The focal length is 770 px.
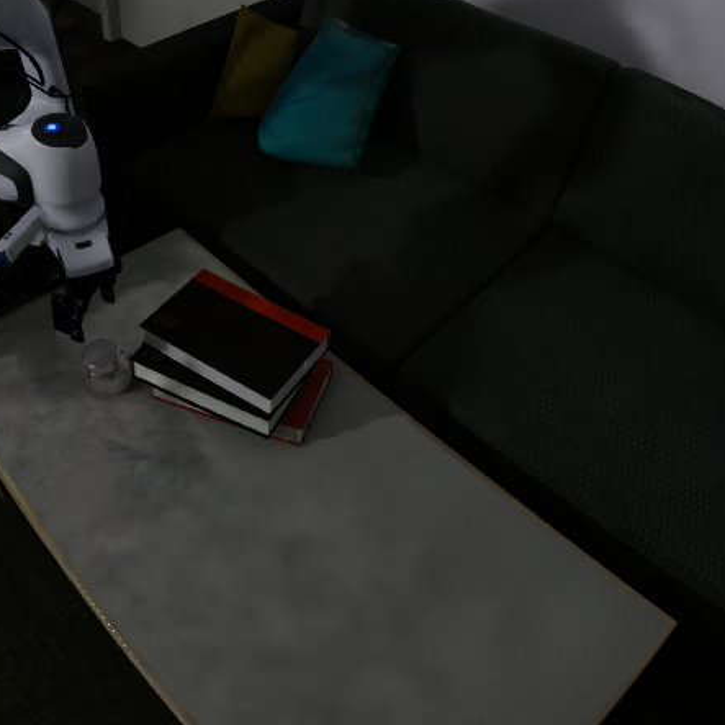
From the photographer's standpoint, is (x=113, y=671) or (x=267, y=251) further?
(x=267, y=251)

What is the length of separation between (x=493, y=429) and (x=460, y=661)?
16.49 inches

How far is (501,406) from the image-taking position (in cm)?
129.6

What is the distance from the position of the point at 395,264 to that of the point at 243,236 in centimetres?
30.8

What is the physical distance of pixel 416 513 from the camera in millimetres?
1112

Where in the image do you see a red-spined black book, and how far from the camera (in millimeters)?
(187,334), 1119 millimeters

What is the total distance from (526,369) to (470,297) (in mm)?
204

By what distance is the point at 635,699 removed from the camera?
136.2cm

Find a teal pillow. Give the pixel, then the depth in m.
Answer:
(337, 97), 1.564 m

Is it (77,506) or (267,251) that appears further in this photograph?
(267,251)

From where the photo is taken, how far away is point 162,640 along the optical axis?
94.3 centimetres

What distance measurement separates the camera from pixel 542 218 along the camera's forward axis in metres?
1.62

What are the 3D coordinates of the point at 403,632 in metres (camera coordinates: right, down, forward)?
(0.061, 0.358, 0.990)

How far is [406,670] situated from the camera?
956 mm

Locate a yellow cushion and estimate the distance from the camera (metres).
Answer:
(256,59), 1.646 metres

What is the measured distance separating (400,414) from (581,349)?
15.26 inches

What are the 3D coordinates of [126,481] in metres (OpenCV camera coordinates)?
(-0.335, 0.183, 1.091)

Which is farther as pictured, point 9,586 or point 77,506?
point 9,586

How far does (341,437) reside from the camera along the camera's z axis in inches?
46.73

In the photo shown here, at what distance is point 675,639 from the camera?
1.25 metres
